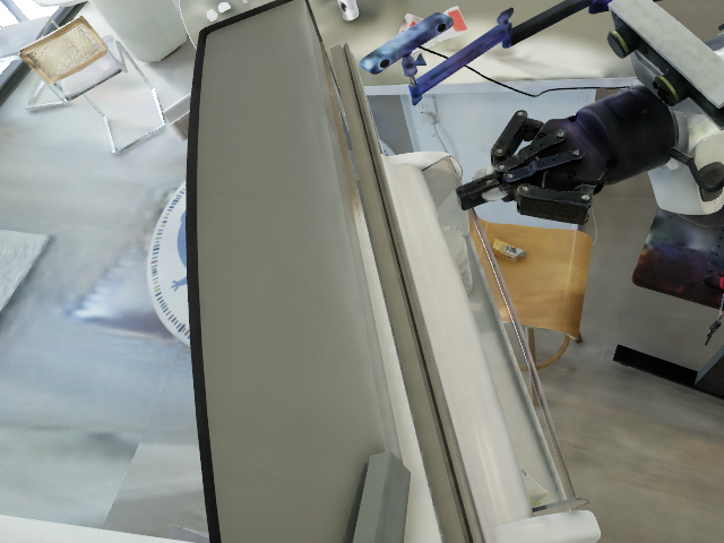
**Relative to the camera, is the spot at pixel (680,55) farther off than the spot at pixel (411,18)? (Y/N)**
N

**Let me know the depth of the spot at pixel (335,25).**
Roughly 193.2 centimetres

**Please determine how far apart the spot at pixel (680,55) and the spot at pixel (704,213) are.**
Roughly 14.6 centimetres

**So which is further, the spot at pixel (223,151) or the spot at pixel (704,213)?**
The spot at pixel (704,213)

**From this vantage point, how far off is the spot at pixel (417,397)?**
Roughly 29.4 centimetres

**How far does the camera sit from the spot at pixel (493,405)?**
Roughly 38.8 centimetres

